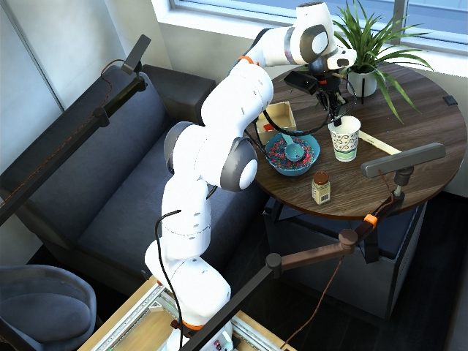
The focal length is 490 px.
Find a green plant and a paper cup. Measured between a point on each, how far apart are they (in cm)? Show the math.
Green plant: at (357, 76), depth ≈ 167.9 cm
Paper cup: at (348, 135), depth ≈ 135.5 cm
Offset across the image ≈ 25.4 cm
Depth offset = 167.9 − 135.5 = 32.4 cm
Distance = √(offset across the image² + depth offset²) = √(25.4² + 32.4²) = 41.2 cm
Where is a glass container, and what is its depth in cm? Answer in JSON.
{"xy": [321, 194], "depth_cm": 145.2}
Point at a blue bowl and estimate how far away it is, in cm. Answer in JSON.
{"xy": [308, 139], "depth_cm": 160.1}
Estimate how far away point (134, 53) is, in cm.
140.1
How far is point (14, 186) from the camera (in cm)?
215.2
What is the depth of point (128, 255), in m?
2.219
